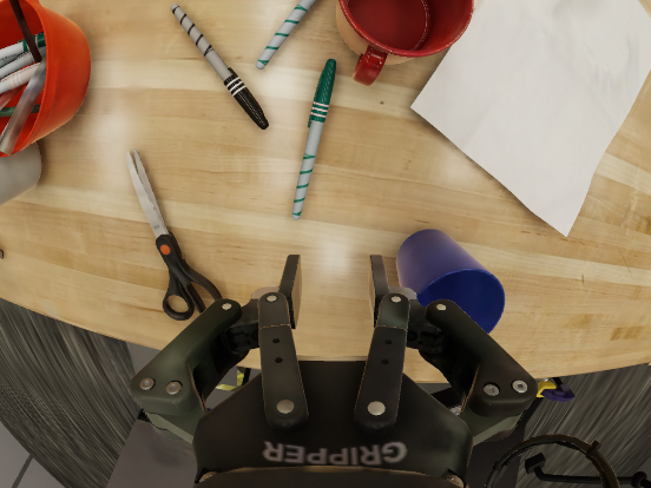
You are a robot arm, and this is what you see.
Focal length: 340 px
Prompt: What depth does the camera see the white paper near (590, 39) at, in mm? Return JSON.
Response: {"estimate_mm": 218}

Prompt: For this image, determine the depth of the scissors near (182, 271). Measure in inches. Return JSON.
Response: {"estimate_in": 12.3}

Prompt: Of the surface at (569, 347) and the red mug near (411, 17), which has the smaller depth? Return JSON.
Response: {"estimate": "red mug near (411, 17)"}

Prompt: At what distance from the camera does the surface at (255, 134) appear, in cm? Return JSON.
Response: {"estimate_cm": 27.3}

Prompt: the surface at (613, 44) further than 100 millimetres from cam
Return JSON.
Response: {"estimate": true}

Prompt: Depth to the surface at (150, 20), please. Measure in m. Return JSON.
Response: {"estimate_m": 0.225}

